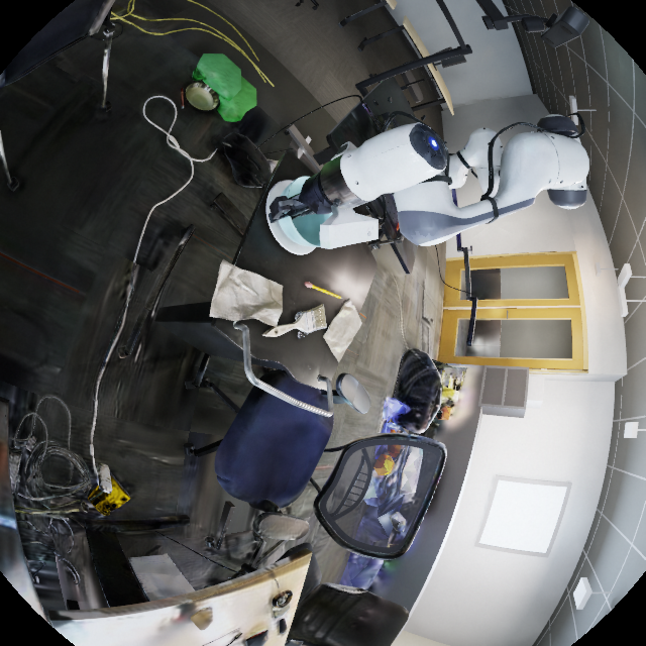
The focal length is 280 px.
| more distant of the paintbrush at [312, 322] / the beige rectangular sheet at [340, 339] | The beige rectangular sheet. |
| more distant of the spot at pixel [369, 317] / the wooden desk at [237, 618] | The spot at pixel [369, 317]. |
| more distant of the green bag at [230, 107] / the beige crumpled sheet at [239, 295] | The green bag. |
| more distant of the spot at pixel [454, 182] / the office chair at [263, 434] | The office chair at [263, 434]. |
